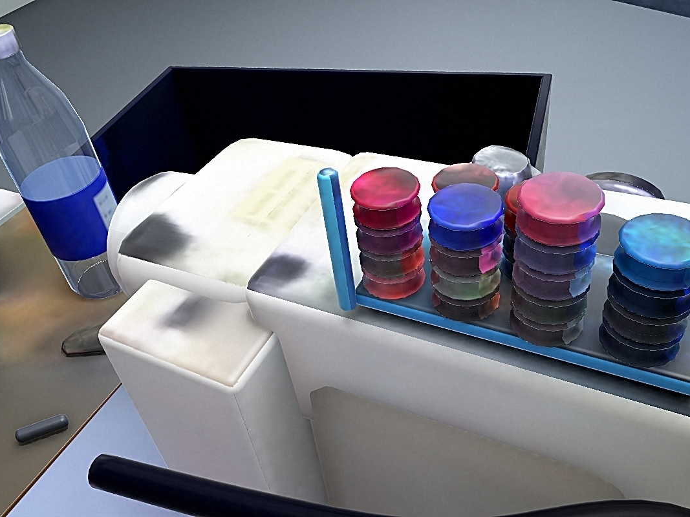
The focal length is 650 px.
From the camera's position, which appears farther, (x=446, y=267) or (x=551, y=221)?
(x=446, y=267)

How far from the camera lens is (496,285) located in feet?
0.604

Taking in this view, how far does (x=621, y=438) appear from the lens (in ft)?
0.604

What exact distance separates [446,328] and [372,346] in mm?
28

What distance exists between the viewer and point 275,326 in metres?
0.229

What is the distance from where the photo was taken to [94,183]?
514mm

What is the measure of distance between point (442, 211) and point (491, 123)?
0.834 metres

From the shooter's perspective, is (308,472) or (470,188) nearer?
(470,188)

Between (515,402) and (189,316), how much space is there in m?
0.119

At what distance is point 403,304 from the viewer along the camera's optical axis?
0.197 m

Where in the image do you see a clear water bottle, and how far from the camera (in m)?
[25,139], 0.466 m

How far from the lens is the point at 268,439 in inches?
9.58

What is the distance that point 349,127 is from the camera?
104.0cm

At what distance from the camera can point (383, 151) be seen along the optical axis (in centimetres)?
105.1

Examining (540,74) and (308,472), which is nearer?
(308,472)

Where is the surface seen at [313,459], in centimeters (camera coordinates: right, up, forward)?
(-1.4, -8.8, 28.6)

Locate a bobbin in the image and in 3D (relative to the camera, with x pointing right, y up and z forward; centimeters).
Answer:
[650,238], at (7.1, 0.5, 15.3)

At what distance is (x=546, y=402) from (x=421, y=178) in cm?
10.8

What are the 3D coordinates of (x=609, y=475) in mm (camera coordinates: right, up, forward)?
(79, -65, 198)
